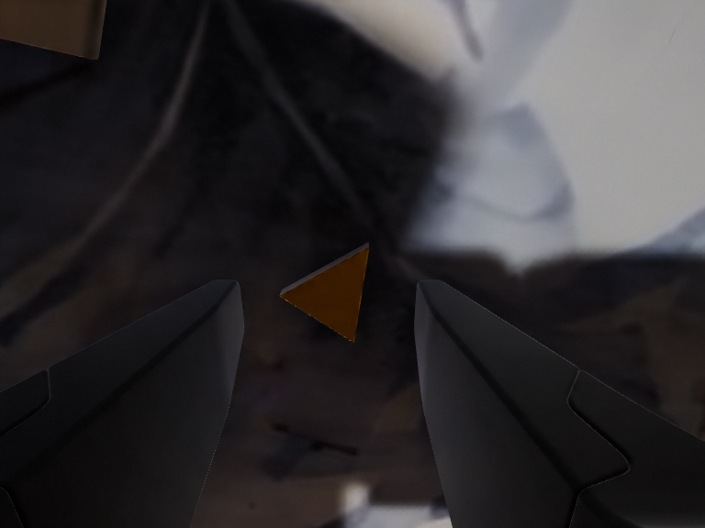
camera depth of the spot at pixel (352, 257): 3.6 inches
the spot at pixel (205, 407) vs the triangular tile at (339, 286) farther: the triangular tile at (339, 286)
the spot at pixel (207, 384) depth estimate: 2.7 inches
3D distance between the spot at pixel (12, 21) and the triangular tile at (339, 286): 2.5 inches
